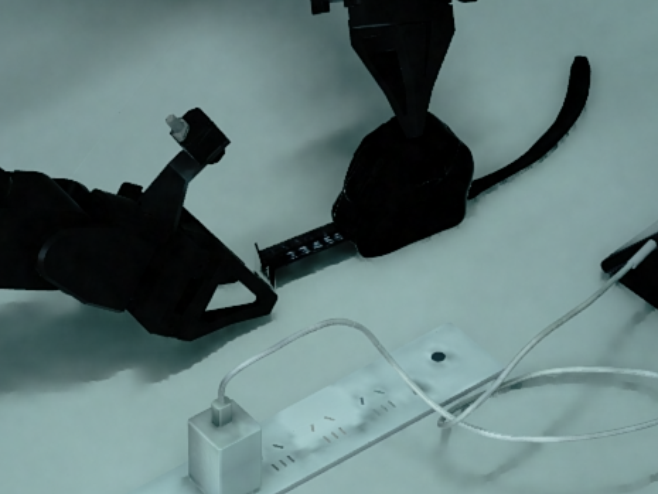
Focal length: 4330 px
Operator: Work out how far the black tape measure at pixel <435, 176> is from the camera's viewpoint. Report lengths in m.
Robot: Approx. 2.90 m
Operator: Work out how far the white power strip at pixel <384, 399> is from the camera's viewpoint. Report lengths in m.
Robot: Approx. 2.81 m
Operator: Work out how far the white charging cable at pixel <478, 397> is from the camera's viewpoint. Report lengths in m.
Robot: Approx. 2.81 m
